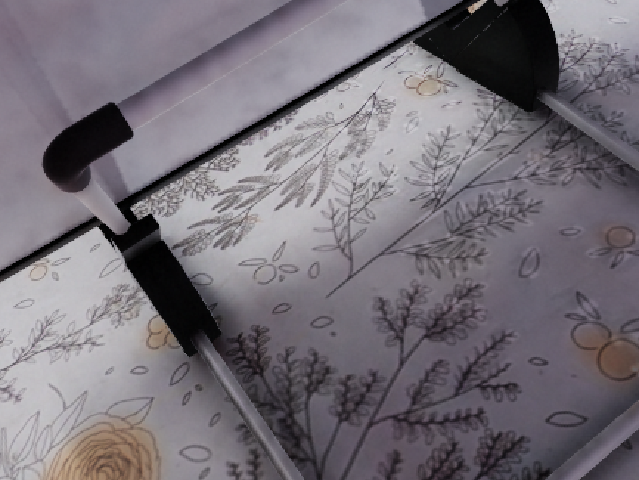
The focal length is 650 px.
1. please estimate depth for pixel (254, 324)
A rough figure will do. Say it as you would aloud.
Twenty-two centimetres.
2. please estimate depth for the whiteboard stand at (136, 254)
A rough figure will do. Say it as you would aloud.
Nineteen centimetres.
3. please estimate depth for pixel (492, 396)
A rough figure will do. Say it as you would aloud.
Nineteen centimetres.
